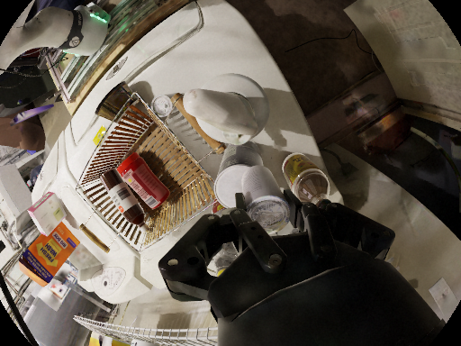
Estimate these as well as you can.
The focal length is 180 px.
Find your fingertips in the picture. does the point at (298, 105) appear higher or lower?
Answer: Higher
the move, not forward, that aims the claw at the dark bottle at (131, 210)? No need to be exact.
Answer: 28cm left; 12cm down
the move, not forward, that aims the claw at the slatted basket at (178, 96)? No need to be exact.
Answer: 11cm left; 12cm up
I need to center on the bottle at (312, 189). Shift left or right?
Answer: Right
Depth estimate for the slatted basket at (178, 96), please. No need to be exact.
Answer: ~24cm
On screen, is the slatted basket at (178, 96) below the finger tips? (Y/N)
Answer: N
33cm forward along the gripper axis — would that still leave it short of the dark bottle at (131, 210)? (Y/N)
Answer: N
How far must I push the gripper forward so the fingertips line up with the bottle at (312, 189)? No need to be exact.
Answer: ~9cm
